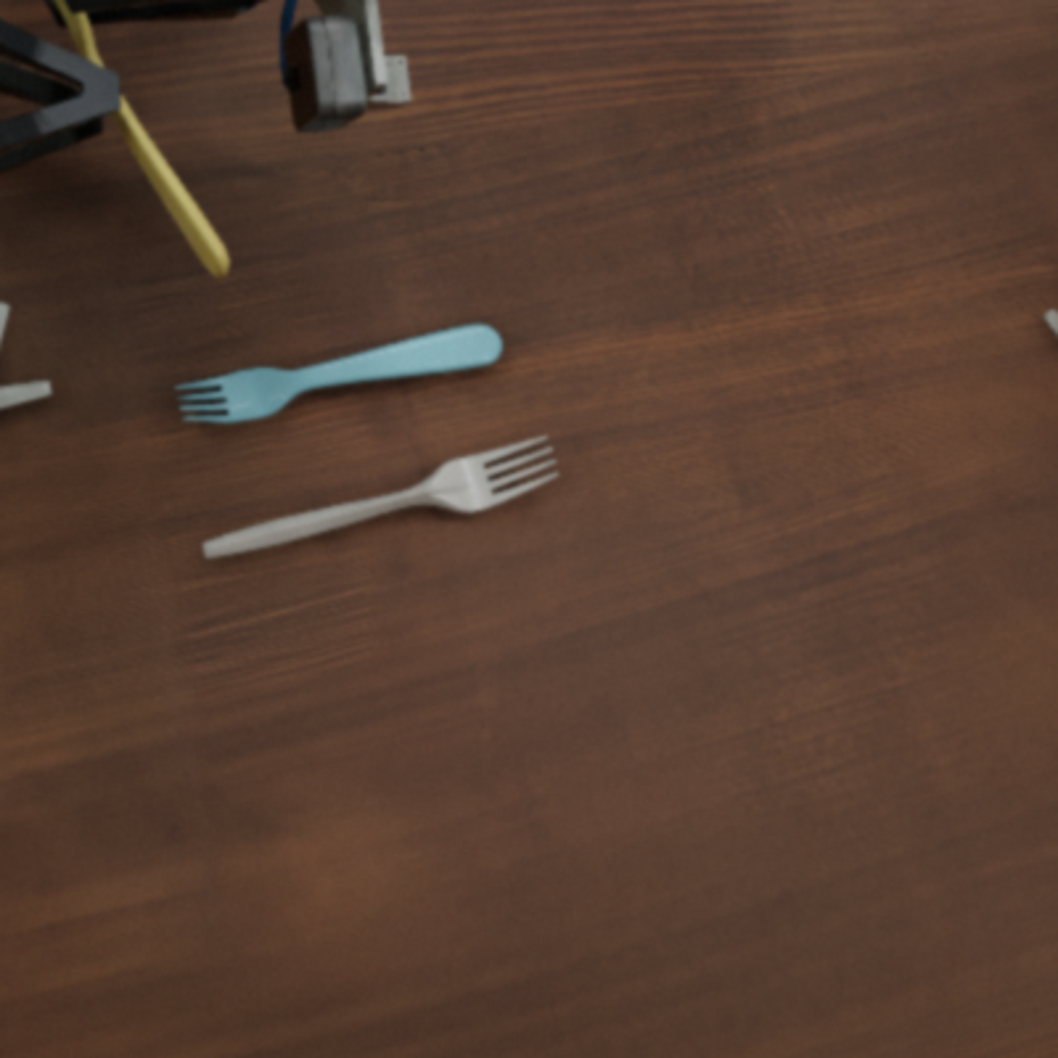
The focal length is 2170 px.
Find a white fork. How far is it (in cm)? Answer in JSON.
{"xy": [469, 474], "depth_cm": 101.4}
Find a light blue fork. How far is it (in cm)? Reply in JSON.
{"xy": [260, 392], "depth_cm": 101.8}
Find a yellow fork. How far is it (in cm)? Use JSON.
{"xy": [183, 202], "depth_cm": 85.6}
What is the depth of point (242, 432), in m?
1.01
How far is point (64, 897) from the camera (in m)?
0.92
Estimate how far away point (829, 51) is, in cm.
113.6
